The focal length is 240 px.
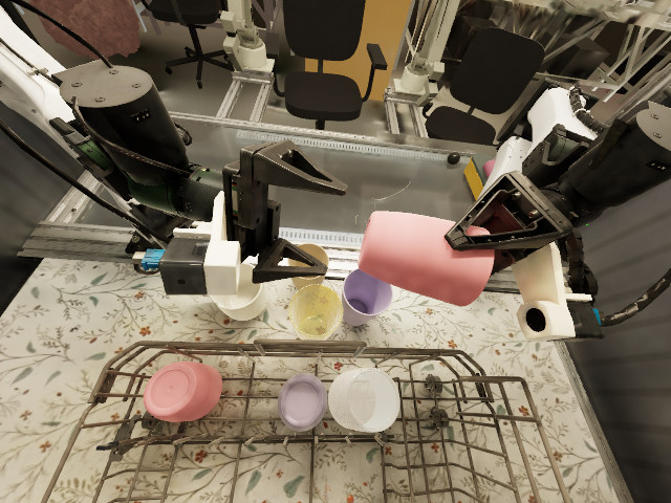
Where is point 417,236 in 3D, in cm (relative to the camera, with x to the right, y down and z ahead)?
(6.9, -1.3, 20.1)

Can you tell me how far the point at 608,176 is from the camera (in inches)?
8.23

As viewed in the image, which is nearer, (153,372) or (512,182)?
(512,182)

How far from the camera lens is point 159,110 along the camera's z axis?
18.6cm

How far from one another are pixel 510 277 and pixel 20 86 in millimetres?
874

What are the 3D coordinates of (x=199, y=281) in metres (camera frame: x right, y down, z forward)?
(-0.091, 0.020, 0.162)

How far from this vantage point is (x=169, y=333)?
456 millimetres

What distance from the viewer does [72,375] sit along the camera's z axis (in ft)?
1.331

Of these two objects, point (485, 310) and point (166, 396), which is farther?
point (485, 310)

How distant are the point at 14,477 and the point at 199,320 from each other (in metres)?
0.294

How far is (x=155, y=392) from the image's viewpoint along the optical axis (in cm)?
29.4

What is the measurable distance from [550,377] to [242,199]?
67.4 cm

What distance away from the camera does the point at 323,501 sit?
0.365 m

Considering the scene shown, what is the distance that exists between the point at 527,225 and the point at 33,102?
46.9 centimetres

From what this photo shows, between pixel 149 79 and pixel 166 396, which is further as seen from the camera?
pixel 166 396

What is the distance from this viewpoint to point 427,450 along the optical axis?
41.1 cm

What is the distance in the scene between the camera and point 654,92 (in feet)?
1.442
